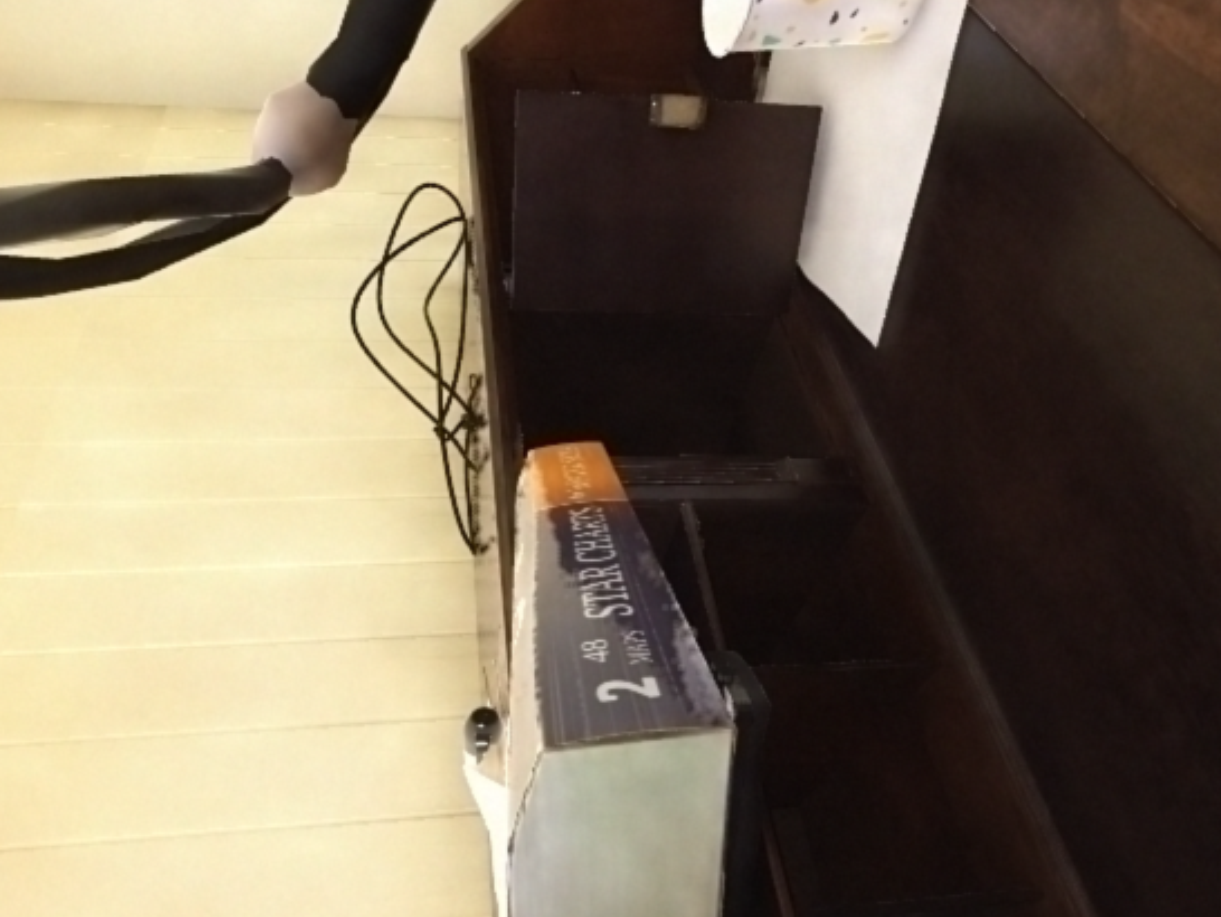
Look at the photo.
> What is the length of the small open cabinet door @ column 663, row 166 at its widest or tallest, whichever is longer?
About 222 millimeters.
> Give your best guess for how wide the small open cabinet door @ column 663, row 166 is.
About 154 millimeters.
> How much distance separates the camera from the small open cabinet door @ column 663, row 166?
About 595 millimeters.
